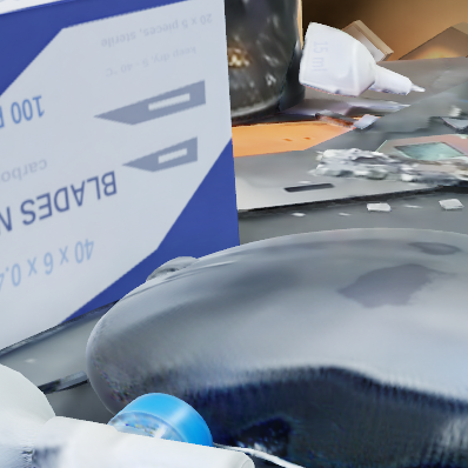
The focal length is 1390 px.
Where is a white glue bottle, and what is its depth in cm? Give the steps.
Location: (346, 67)
Opposite edges: (302, 52), (425, 89)
Apparent size = sqrt((425 - 302)**2 + (89 - 52)**2) = 128 px
Actual size ~ 4.7 cm
Distance from the camera = focal length * actual size / apparent size = 1390 * 4.7 / 128 = 51.0 cm
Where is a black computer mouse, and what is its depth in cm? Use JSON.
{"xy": [383, 365], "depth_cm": 22.5}
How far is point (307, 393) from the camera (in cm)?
22.8
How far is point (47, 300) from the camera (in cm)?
29.8
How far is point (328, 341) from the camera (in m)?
0.228
